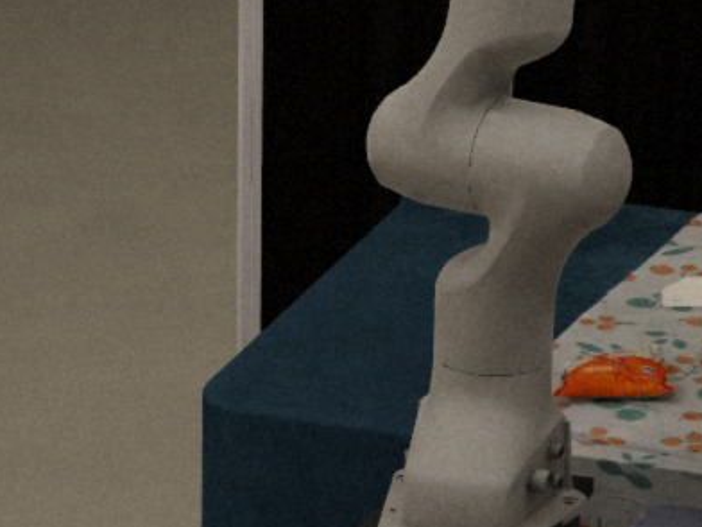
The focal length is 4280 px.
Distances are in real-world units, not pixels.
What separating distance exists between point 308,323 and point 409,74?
84.8 centimetres

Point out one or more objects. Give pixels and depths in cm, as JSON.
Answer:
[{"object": "orange snack package", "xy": [600, 379], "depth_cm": 426.0}]

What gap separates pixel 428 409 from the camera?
3948 mm

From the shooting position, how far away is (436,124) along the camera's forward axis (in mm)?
3869

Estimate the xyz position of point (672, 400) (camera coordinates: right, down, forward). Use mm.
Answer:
(321, 137, 4269)

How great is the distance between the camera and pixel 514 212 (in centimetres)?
384.6

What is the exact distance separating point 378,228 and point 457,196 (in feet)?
2.874

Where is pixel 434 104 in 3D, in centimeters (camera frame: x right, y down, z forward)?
(7.5, -14.3, 386.6)

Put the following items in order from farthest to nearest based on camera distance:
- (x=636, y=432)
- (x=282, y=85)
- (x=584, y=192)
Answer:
(x=282, y=85) > (x=636, y=432) > (x=584, y=192)

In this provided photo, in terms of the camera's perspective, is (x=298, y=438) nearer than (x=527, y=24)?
No

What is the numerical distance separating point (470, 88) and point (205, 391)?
1.871 feet

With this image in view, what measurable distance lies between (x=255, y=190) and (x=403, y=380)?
0.879m

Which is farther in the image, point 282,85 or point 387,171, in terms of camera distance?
point 282,85

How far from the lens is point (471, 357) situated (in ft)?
12.841

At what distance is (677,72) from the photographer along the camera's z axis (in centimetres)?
519.6

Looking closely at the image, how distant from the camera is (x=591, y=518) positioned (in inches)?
163.23

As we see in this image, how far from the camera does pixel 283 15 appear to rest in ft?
16.761

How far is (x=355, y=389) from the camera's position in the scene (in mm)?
4287
